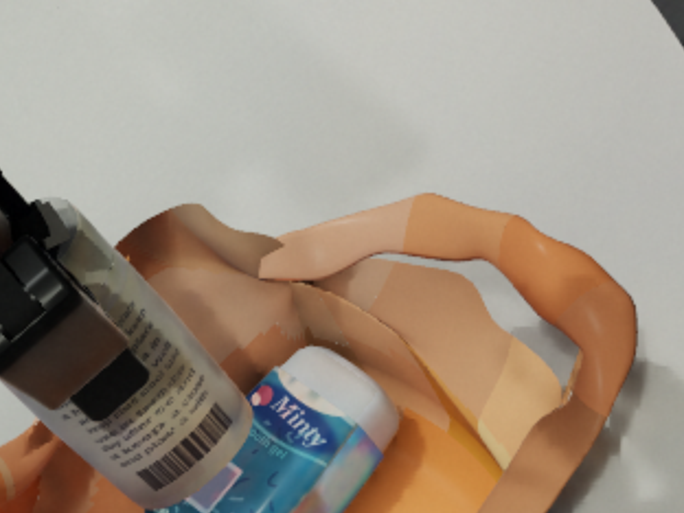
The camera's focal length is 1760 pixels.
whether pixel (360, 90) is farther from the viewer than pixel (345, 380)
Yes

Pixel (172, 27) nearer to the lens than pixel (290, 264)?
No

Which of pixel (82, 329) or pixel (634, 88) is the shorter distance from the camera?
Pixel (82, 329)

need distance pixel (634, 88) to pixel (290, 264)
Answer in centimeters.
About 17.1cm

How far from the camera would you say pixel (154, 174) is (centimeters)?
About 78.9cm

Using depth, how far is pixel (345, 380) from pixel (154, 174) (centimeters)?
About 18.8cm

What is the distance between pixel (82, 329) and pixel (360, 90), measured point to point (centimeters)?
About 37.2cm

